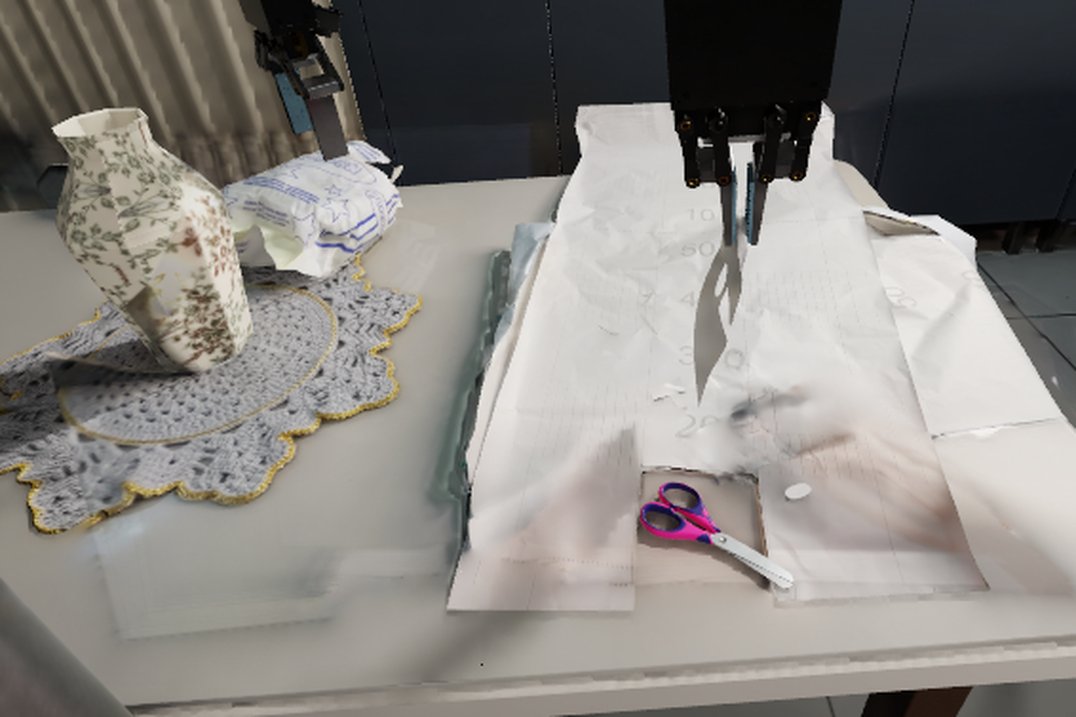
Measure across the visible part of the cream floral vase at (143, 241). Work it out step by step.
Real span ~ 13.9 cm
Opposite edges: (95, 281), (212, 186)
Span in the image = sqrt((212 - 95)**2 + (281 - 186)**2) = 151 px
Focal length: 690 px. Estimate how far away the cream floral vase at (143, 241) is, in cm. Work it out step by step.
Distance from the camera = focal length * real span / span in the image = 690 * 13.9 / 151 = 63.5 cm
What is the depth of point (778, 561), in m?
0.527
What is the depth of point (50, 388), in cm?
73.5
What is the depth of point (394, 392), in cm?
70.3
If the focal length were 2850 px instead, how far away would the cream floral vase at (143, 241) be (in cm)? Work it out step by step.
Distance from the camera = focal length * real span / span in the image = 2850 * 13.9 / 151 = 262.4 cm
